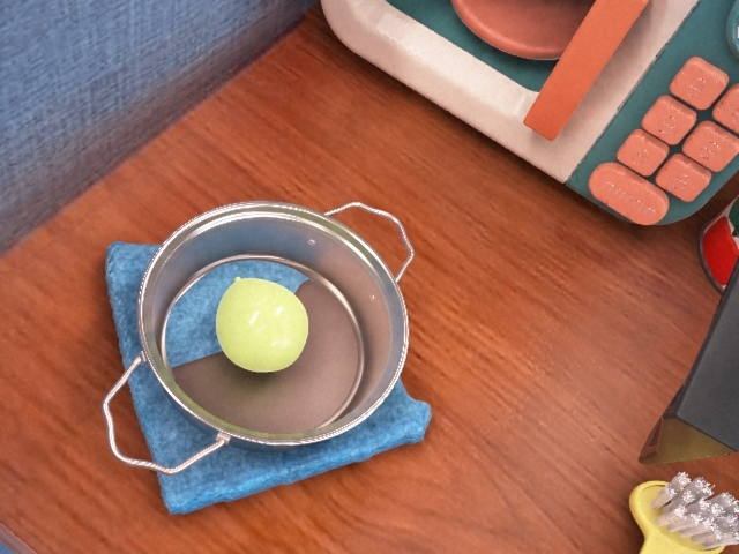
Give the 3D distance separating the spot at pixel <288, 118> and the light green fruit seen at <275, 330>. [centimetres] 15.1 cm.
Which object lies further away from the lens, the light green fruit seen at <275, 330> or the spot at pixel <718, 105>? The spot at pixel <718, 105>.
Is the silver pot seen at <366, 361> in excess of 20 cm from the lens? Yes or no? Yes.
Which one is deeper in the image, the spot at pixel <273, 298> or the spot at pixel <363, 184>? The spot at pixel <363, 184>.
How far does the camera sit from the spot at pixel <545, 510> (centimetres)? 31.9 cm.
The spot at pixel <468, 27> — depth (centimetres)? 40.1 cm.
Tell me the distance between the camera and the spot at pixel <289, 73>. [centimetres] 41.3 cm.
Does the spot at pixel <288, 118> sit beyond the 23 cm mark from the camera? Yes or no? Yes.
